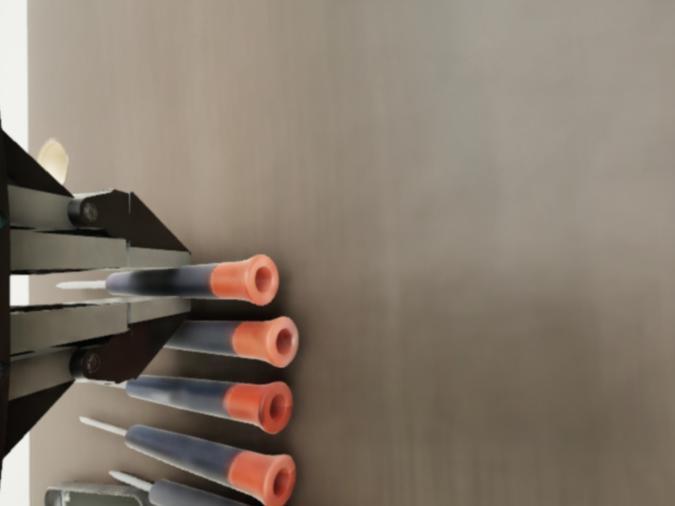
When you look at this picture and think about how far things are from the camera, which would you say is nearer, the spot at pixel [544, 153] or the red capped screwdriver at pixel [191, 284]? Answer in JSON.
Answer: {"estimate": "spot at pixel [544, 153]"}
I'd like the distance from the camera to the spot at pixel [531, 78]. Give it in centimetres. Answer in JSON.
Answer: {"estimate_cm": 11.3}
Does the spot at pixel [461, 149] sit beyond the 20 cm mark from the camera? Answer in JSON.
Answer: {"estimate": false}
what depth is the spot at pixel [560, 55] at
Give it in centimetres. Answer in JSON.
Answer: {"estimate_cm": 11.0}
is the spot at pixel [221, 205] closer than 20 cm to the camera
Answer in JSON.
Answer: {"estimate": true}
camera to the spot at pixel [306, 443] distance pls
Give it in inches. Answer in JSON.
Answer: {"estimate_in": 5.6}
